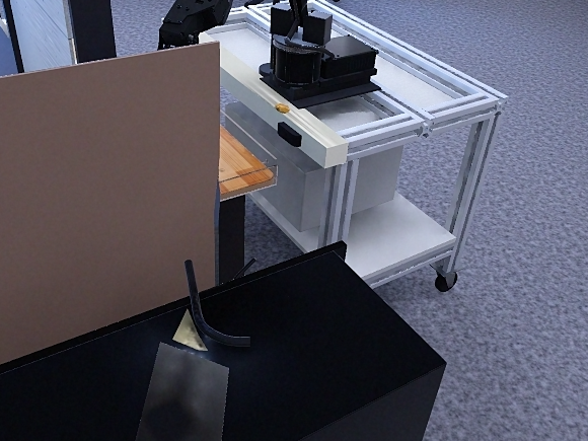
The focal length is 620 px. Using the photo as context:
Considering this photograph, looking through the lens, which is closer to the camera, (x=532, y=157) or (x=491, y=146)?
(x=491, y=146)

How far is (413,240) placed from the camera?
1.386 metres

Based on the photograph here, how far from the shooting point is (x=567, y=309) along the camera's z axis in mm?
1522

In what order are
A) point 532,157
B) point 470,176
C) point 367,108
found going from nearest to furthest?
point 367,108
point 470,176
point 532,157

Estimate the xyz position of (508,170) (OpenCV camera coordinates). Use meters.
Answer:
(0.694, -0.161, 2.026)

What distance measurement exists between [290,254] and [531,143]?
1.073m

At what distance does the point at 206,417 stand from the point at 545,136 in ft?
6.523

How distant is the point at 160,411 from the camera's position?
0.571 meters

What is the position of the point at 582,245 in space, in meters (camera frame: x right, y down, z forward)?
(0.796, 0.070, 1.731)

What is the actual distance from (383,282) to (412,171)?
729mm

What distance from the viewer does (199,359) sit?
62.2 centimetres

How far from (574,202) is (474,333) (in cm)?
70.9

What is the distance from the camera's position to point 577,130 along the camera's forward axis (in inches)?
90.01

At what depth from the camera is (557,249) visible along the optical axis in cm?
170.9

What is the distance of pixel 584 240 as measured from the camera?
1.750 meters

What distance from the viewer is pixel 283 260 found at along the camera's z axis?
1600 mm

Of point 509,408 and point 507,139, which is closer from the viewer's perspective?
point 509,408
